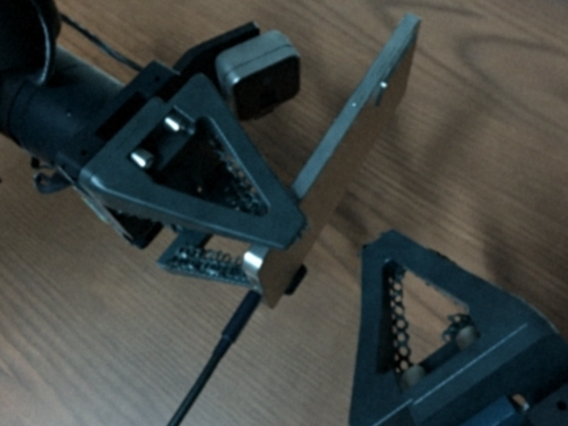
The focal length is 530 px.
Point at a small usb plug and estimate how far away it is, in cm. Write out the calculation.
Position in the image: (232, 331)
Opposite edges: (218, 353), (258, 289)
Size in pixels = sqrt((258 - 218)^2 + (353 - 289)^2) = 75 px
Physical size: about 3.2 cm
Distance = focal length * physical size / size in pixels = 530 * 3.2 / 75 = 22.6 cm
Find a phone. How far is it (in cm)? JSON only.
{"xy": [268, 271], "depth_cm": 23.1}
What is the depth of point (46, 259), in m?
0.404
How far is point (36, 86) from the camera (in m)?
0.261
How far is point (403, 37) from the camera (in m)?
0.274
